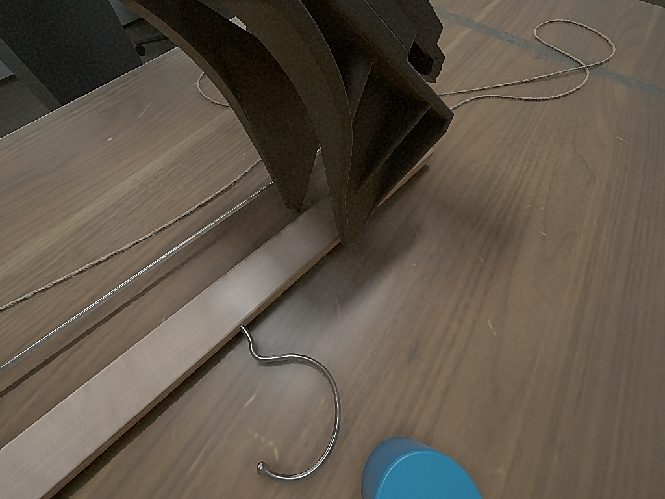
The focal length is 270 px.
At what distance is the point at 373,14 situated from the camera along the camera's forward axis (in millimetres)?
65

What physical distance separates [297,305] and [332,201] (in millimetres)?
66

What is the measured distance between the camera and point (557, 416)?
0.449 feet

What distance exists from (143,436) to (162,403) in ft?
0.048

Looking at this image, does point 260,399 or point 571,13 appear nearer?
point 260,399

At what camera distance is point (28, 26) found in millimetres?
336

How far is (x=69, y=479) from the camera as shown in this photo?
0.113m

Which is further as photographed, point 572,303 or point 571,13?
point 571,13

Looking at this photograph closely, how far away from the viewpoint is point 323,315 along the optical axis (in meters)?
0.156

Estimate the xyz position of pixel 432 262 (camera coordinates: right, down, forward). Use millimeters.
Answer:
(64, 9, 174)

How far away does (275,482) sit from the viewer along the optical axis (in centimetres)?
12.1

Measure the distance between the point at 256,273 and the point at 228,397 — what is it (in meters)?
0.062

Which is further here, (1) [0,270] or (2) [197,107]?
(2) [197,107]

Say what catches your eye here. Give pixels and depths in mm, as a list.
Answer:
- thin thread (459, 104): 246 mm

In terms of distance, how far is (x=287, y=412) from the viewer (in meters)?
0.133

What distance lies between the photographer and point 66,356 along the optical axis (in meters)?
0.141

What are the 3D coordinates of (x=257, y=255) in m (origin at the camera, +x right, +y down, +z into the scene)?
(-0.042, 0.003, 0.153)

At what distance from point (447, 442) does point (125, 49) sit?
2.067 ft
